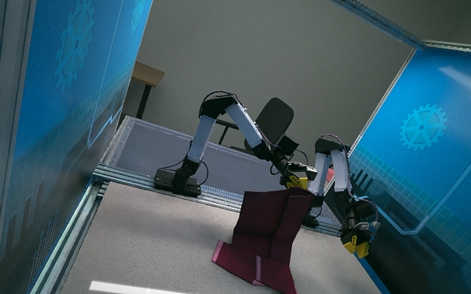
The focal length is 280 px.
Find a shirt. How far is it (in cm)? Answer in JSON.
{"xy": [257, 229], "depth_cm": 102.9}
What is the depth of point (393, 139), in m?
1.377
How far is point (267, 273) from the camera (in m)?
0.930
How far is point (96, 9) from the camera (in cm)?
45.6
